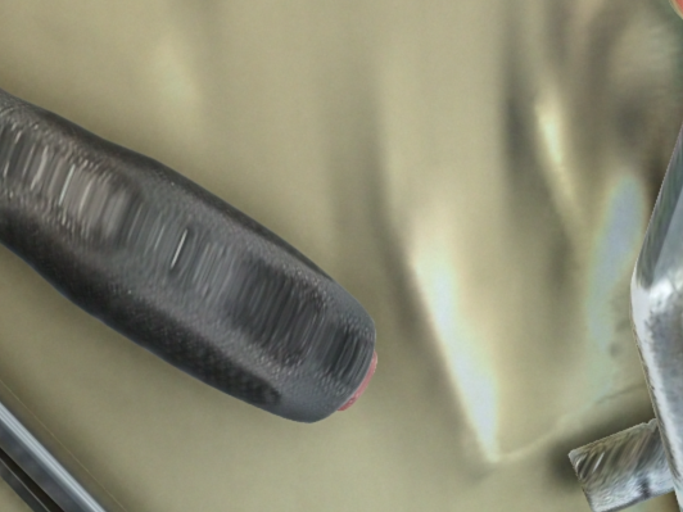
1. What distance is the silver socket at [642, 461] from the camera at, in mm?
206 mm, roughly.
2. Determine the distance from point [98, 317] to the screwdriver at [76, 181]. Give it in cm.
Looks like 2.6 cm.
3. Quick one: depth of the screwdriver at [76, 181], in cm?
I'd estimate 16.9 cm.
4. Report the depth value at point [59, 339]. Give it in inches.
8.2 in.
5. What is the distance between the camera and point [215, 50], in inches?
7.2 in or so.
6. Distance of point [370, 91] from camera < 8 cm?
no
